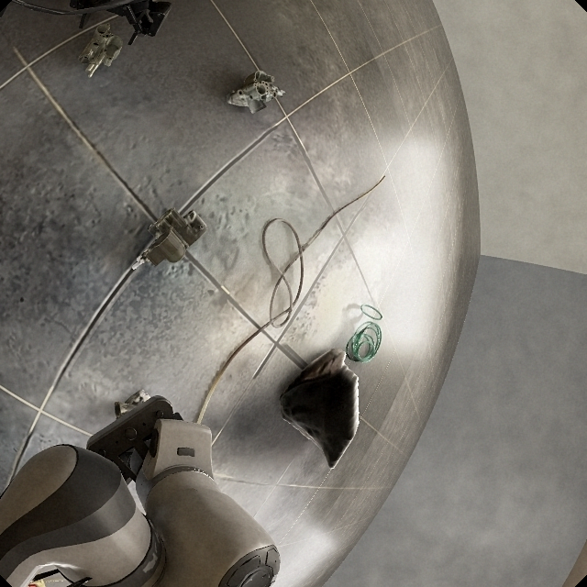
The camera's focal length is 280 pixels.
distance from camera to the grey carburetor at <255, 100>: 48.8 centimetres
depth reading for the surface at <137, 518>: 13.4 centimetres
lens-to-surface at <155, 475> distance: 21.7 centimetres
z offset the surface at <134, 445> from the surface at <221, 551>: 11.3 centimetres
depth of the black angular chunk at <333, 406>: 69.5 centimetres
